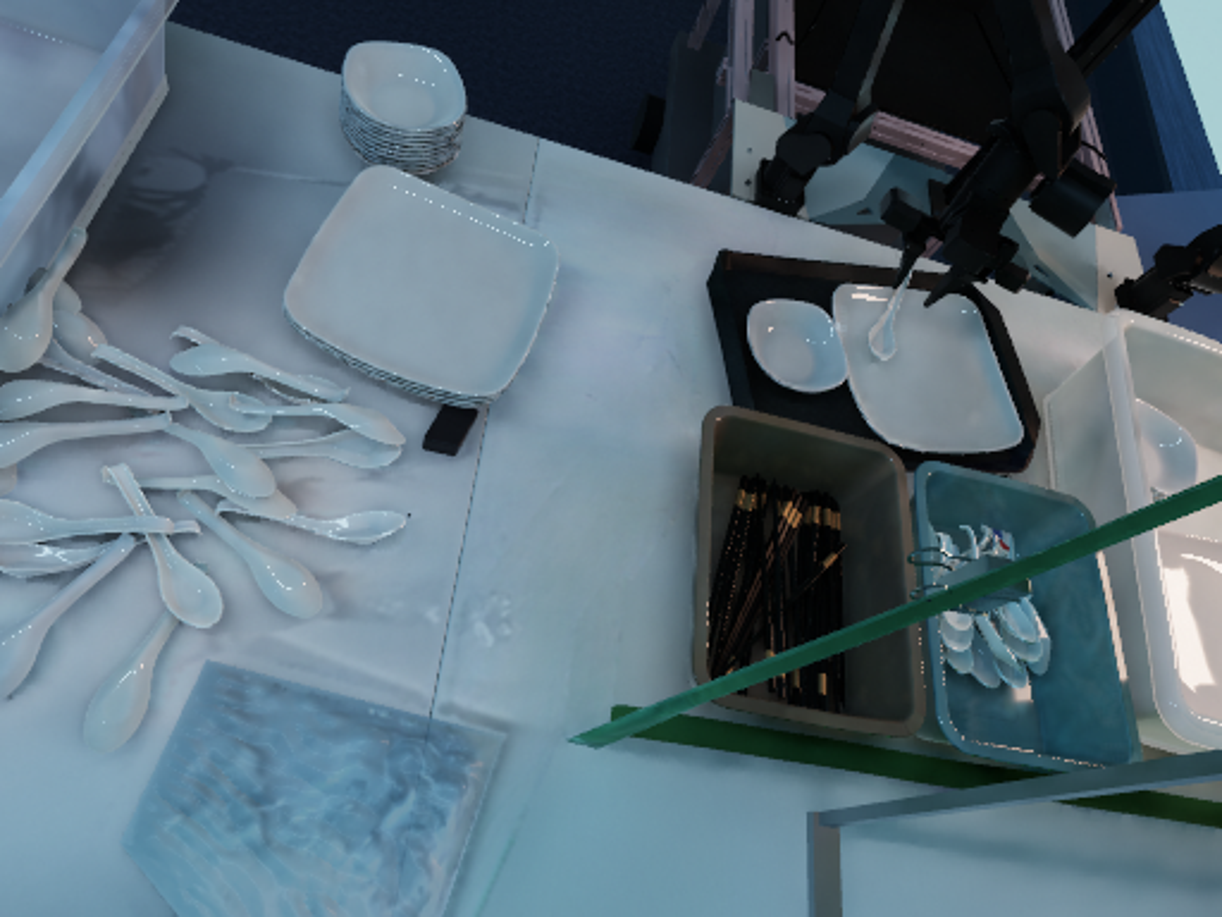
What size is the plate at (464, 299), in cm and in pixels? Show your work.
True size ≈ 24.2 cm
Opposite edges: (314, 236), (536, 334)
Size in pixels = √((536 - 314)² + (334 - 236)²) = 243 px
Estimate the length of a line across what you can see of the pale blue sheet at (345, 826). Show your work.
True size ≈ 24.7 cm
Opposite edges: (150, 776), (462, 857)
Size in pixels = √((462 - 150)² + (857 - 776)²) = 322 px
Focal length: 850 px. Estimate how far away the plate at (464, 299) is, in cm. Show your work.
Distance from the camera = focal length · true size / size in pixels = 850 · 24.2 / 243 = 84.7 cm
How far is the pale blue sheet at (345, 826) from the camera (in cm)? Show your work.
Distance from the camera = focal length · true size / size in pixels = 850 · 24.7 / 322 = 65.2 cm
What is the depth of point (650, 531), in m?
0.869
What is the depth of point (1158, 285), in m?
1.218
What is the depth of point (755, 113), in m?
1.223
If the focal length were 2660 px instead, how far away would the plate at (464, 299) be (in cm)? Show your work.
Distance from the camera = focal length · true size / size in pixels = 2660 · 24.2 / 243 = 264.9 cm
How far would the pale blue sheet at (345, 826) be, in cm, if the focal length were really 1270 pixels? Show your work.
Distance from the camera = focal length · true size / size in pixels = 1270 · 24.7 / 322 = 97.4 cm
